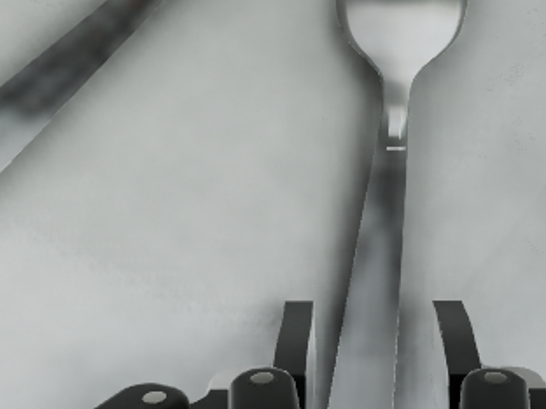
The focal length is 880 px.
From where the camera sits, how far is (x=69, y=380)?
0.220 m

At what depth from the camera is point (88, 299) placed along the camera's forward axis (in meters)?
0.210

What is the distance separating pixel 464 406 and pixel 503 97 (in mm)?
76

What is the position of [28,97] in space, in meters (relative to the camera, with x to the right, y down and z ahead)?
(-0.048, -0.021, 0.177)

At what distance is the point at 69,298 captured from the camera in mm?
209

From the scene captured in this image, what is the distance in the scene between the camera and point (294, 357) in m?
0.176

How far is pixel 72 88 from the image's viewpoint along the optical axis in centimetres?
17.7

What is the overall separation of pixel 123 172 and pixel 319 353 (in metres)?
0.068

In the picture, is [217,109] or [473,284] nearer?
[217,109]

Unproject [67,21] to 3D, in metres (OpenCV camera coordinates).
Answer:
(-0.041, -0.037, 0.179)

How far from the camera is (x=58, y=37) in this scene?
0.181 m

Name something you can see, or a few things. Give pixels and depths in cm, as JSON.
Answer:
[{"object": "fork", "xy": [389, 4], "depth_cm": 17.7}]

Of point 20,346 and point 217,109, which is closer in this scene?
point 217,109

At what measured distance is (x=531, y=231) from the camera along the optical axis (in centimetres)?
21.0

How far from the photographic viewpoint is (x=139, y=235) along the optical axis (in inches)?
8.00

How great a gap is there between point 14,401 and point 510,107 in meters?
0.136

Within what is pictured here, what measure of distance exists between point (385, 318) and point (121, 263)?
6.2 centimetres
